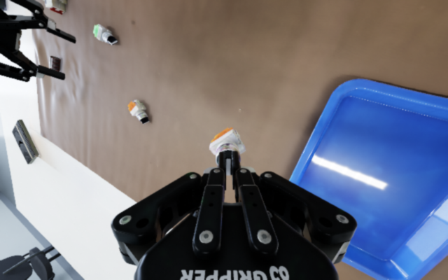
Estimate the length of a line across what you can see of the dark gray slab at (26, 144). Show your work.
True size ≈ 22.7 cm
Edges: (16, 123), (34, 160)
Size in the image = √((34 − 16)² + (160 − 123)²) = 41 px
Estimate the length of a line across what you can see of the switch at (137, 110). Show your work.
True size ≈ 7.8 cm
Edges: (132, 100), (145, 123)
Size in the image = √((145 − 132)² + (123 − 100)²) = 26 px
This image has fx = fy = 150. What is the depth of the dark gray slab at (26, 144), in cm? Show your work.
Distance from the camera = focal length × true size / size in the image = 150 × 22.7 / 41 = 83.0 cm
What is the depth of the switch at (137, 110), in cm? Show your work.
Distance from the camera = focal length × true size / size in the image = 150 × 7.8 / 26 = 45.0 cm
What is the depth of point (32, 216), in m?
1.098
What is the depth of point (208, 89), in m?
0.400
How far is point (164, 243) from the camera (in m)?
0.071
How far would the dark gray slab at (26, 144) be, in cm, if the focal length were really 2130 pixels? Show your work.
Distance from the camera = focal length × true size / size in the image = 2130 × 22.7 / 41 = 1179.3 cm
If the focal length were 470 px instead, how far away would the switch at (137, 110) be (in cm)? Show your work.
Distance from the camera = focal length × true size / size in the image = 470 × 7.8 / 26 = 141.0 cm
